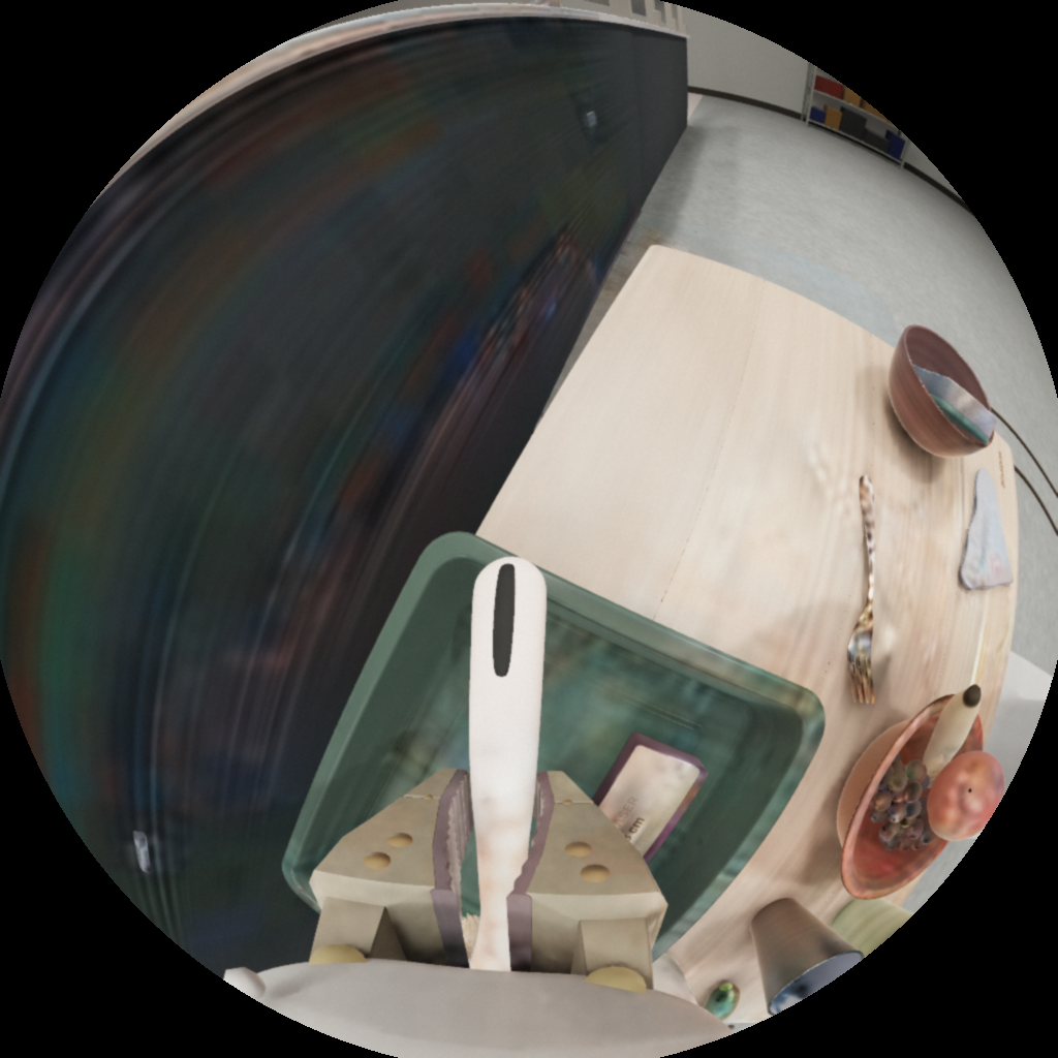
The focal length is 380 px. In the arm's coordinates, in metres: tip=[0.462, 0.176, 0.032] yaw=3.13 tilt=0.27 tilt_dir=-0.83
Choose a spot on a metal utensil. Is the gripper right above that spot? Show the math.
Metal utensil: at (859, 645)
Going straight down, the gripper lands at: (542, 732)
Gap right in the image ≈ 0.257 m
Gap up in the image ≈ 0.040 m
Image right, in the arm's axes = (cos(yaw), sin(yaw)) = (cos(3.13), sin(3.13)) = (-1.000, 0.012)
Image up, in the arm's axes = (-sin(yaw), cos(yaw)) = (-0.012, -1.000)
Move = gap right * image right + gap up * image up = 0.257 * (-1.000, 0.012) + 0.040 * (-0.012, -1.000) = (-0.257, -0.037) m
Target = tip + move = (0.462, 0.176) + (-0.257, -0.037) = (0.205, 0.139) m
Distance to move = sqrt((-0.257)^2 + (-0.037)^2) = 0.260 m
Lined up (within 0.02 m)? 0.260 >= 0.02, so no
